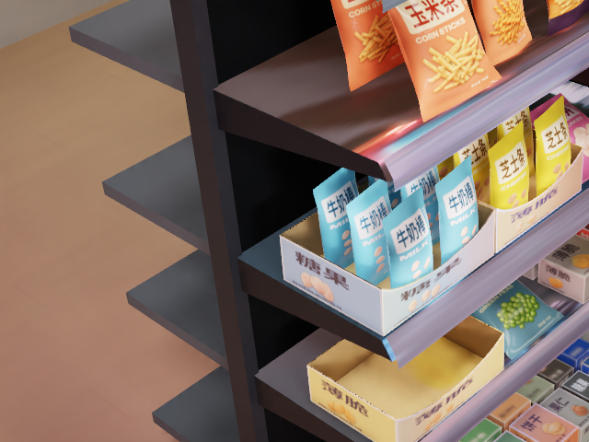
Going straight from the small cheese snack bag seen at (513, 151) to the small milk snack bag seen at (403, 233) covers 0.28 meters.
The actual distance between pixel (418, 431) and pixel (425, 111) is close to 0.61 meters.
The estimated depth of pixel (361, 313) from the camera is 1.87 meters.
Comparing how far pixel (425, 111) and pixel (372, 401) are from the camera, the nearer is pixel (425, 111).
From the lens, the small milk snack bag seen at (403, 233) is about 1.82 meters away.
